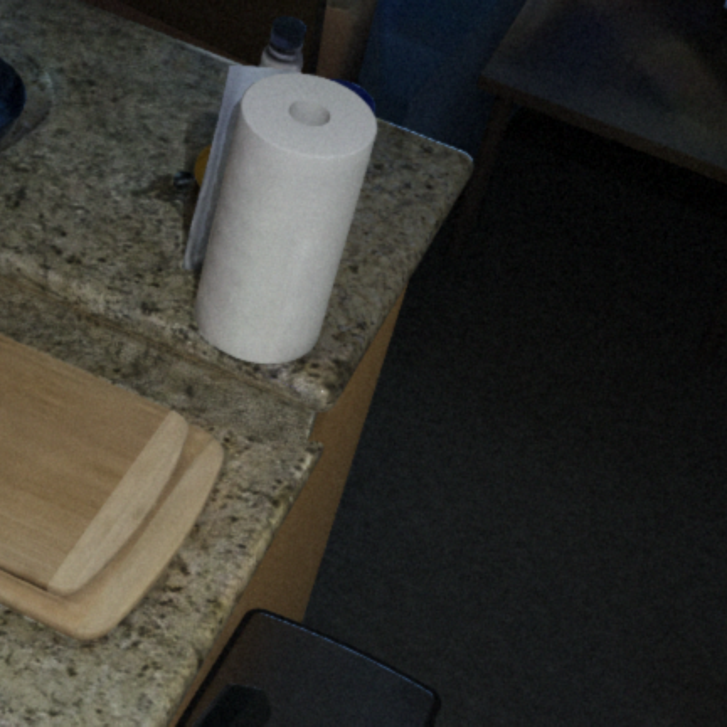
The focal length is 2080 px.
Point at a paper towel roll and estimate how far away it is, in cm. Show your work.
Location: (283, 209)
Edge pixels: (240, 358), (309, 74)
Size in the image = √((309 − 240)² + (358 − 74)²) = 292 px
Actual size ≈ 30.7 cm
Distance from the camera = focal length × actual size / size in the image = 2080 × 30.7 / 292 = 218.7 cm
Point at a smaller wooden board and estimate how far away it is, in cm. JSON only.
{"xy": [83, 448], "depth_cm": 217.6}
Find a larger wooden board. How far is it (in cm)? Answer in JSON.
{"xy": [125, 573], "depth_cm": 208.2}
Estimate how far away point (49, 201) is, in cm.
233.8
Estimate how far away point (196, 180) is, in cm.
240.8
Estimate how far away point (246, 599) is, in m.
2.462
